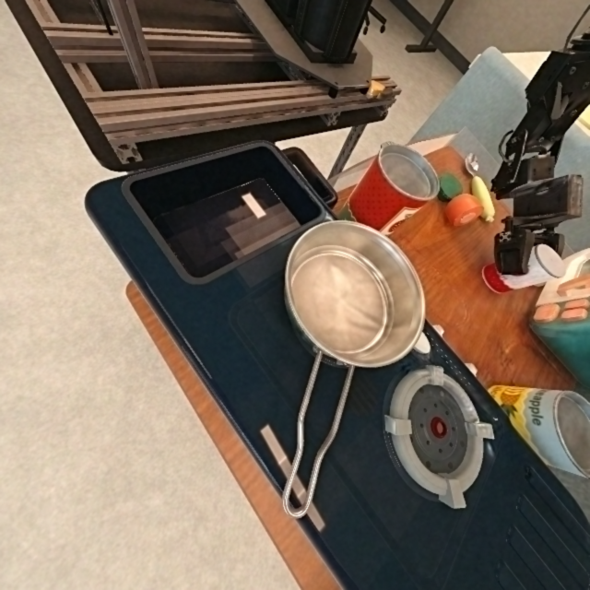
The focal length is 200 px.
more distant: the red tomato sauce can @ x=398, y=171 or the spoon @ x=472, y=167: the spoon
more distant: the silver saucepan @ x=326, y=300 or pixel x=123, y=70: pixel x=123, y=70
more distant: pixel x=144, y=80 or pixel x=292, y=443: pixel x=144, y=80
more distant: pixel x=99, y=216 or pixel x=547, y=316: pixel x=547, y=316
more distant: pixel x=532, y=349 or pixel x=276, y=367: pixel x=532, y=349
